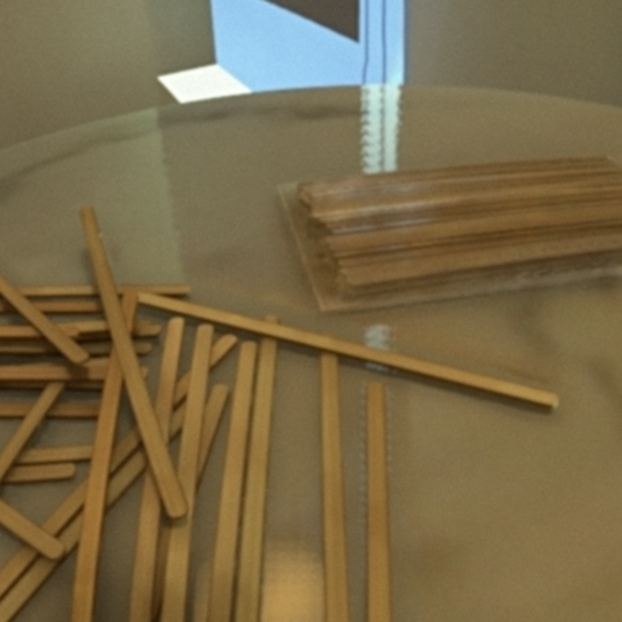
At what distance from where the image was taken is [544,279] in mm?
217

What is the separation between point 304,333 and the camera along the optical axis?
196 millimetres

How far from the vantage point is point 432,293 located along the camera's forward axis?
21.3cm

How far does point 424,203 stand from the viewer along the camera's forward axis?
0.240 metres

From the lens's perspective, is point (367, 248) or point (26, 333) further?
point (367, 248)

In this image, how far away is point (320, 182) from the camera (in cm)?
26.1

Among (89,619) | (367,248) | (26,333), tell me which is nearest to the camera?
(89,619)

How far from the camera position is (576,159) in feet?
0.897

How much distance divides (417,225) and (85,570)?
0.152 m

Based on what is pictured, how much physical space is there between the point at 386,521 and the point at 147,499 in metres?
0.055

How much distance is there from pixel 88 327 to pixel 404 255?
0.329 ft

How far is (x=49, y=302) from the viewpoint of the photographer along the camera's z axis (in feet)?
0.722

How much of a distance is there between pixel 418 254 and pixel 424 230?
14 millimetres

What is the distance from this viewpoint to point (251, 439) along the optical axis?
168 mm

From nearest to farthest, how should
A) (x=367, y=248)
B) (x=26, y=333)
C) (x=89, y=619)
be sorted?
(x=89, y=619) < (x=26, y=333) < (x=367, y=248)

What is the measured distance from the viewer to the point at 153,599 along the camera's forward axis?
131 millimetres

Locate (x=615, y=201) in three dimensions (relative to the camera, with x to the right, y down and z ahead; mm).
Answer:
(115, -43, 240)

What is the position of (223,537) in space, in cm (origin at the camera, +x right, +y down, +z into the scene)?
(-2.0, 5.0, 14.5)

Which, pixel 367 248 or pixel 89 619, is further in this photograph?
pixel 367 248

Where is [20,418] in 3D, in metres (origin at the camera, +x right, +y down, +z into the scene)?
(-0.082, 0.029, 0.179)

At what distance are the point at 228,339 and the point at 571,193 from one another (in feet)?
0.457

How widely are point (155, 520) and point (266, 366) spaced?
5.8 cm
